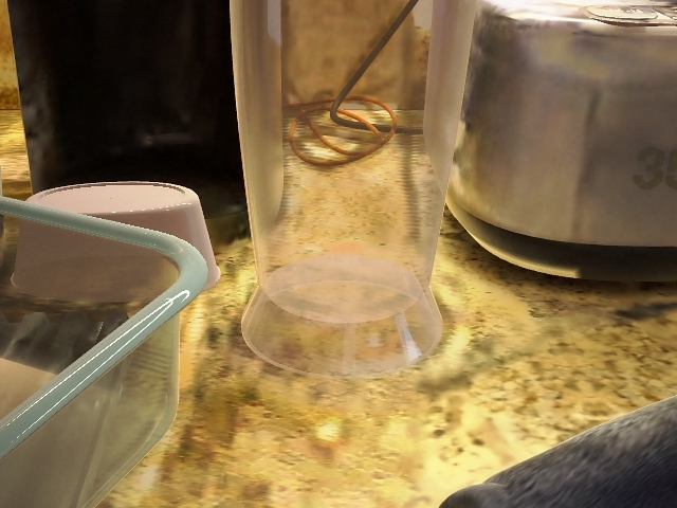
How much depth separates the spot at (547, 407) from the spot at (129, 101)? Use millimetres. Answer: 169
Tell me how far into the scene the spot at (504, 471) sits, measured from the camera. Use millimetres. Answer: 254
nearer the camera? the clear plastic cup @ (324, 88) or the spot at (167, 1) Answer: clear plastic cup @ (324, 88)
